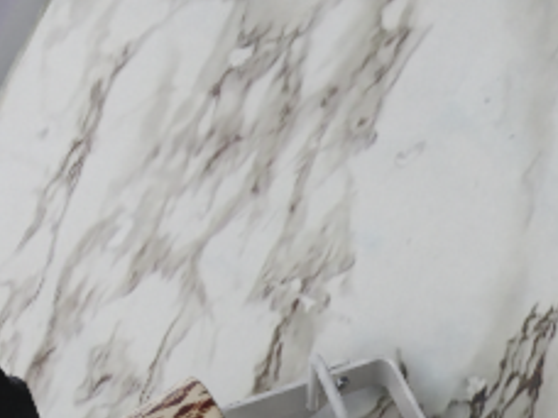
From where this photo was taken, how far away is the white wire dish rack near (270, 416)? No need to be exact.
Answer: 32 cm
Which would the camera see as farther away: the surface at (556, 133) or the surface at (304, 62)?
Answer: The surface at (304, 62)
Checking: how far is the surface at (113, 13) from my camera right now? No need to be exact.
Answer: 50 cm
